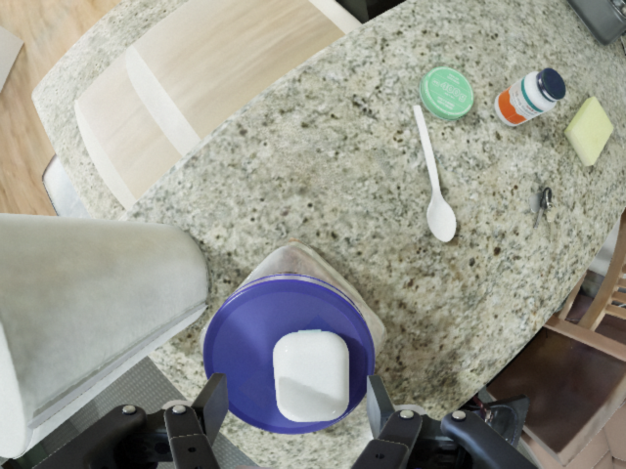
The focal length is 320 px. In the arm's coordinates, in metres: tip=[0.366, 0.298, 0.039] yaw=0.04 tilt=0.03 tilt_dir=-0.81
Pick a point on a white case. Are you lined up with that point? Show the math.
White case: pixel (323, 366)
Where the gripper would land: (299, 370)
Gap right in the picture ~ 0.013 m
Gap up in the picture ~ 0.002 m
Picture right, in the arm's axes = (cos(yaw), sin(yaw)) = (cos(0.04), sin(0.04)) = (0.999, 0.040)
Picture up, in the arm's axes = (-sin(yaw), cos(yaw)) = (-0.040, 0.999)
Move = gap right * picture right + gap up * picture up = 0.013 * (0.999, 0.040) + 0.002 * (-0.040, 0.999) = (0.013, 0.003) m
Target = tip + move = (0.366, 0.298) + (0.013, 0.003) = (0.379, 0.301) m
Distance to move = sqrt(0.013**2 + 0.003**2) = 0.013 m
Lined up (within 0.02 m)? 0.013 < 0.02, so yes
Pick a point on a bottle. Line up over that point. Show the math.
Bottle: pixel (527, 97)
Where the gripper would land: (299, 370)
Gap right in the picture ~ 0.264 m
Gap up in the picture ~ 0.236 m
Picture right, in the arm's axes = (cos(yaw), sin(yaw)) = (cos(0.04), sin(0.04)) = (0.999, 0.040)
Picture up, in the arm's axes = (-sin(yaw), cos(yaw)) = (-0.040, 0.999)
Move = gap right * picture right + gap up * picture up = 0.264 * (0.999, 0.040) + 0.236 * (-0.040, 0.999) = (0.254, 0.246) m
Target = tip + move = (0.366, 0.298) + (0.254, 0.246) = (0.620, 0.544) m
Distance to move = sqrt(0.254**2 + 0.246**2) = 0.354 m
Lined up to begin with (within 0.02 m)? 0.354 >= 0.02, so no
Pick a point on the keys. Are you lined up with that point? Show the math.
Keys: pixel (539, 198)
Where the gripper would land: (299, 370)
Gap right in the picture ~ 0.327 m
Gap up in the picture ~ 0.122 m
Picture right, in the arm's axes = (cos(yaw), sin(yaw)) = (cos(0.04), sin(0.04)) = (0.999, 0.040)
Picture up, in the arm's axes = (-sin(yaw), cos(yaw)) = (-0.040, 0.999)
Move = gap right * picture right + gap up * picture up = 0.327 * (0.999, 0.040) + 0.122 * (-0.040, 0.999) = (0.322, 0.135) m
Target = tip + move = (0.366, 0.298) + (0.322, 0.135) = (0.688, 0.433) m
Distance to move = sqrt(0.322**2 + 0.135**2) = 0.349 m
Lined up (within 0.02 m)? 0.349 >= 0.02, so no
